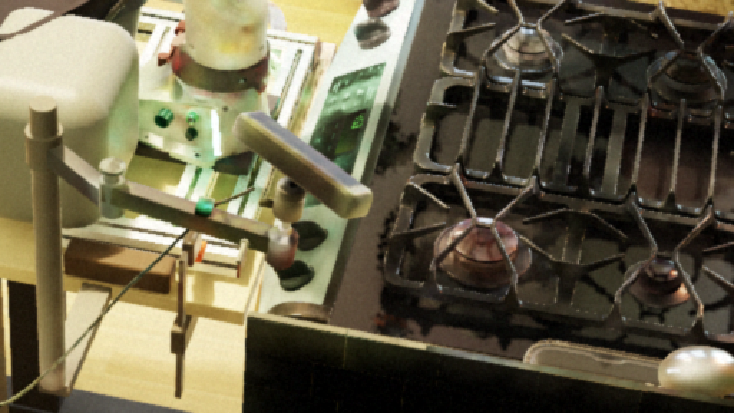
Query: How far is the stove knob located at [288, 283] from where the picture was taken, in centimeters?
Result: 265 centimeters
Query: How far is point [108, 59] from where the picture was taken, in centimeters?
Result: 273 centimeters
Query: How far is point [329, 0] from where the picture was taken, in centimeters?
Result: 468 centimeters
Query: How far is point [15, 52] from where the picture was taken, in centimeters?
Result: 272 centimeters
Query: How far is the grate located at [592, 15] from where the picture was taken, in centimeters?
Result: 301 centimeters
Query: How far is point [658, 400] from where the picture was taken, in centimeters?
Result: 212 centimeters
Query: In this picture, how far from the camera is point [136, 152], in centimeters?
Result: 289 centimeters
